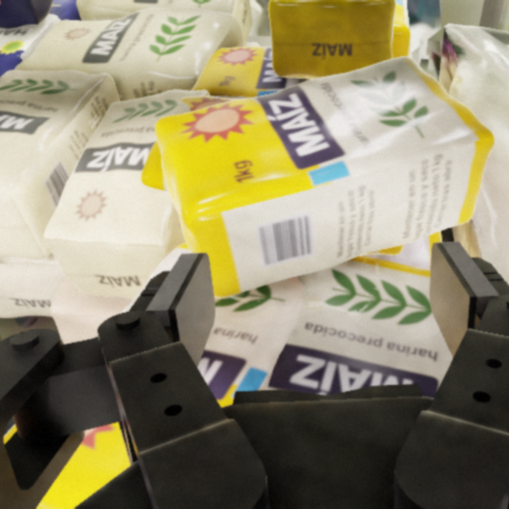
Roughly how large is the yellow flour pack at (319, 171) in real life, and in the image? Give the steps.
True size: about 16.0 cm
Endpoints: (177, 212), (483, 125)
Size in the image = sqrt((483 - 177)^2 + (212 - 125)^2) = 318 px
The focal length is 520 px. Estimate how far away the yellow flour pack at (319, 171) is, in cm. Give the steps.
Distance from the camera = focal length * true size / size in the image = 520 * 16.0 / 318 = 26.2 cm
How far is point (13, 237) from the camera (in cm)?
36.6
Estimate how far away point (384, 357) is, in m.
0.257
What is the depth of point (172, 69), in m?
0.464
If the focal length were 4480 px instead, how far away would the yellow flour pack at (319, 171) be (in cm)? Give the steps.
Distance from the camera = focal length * true size / size in the image = 4480 * 16.0 / 318 = 225.4 cm
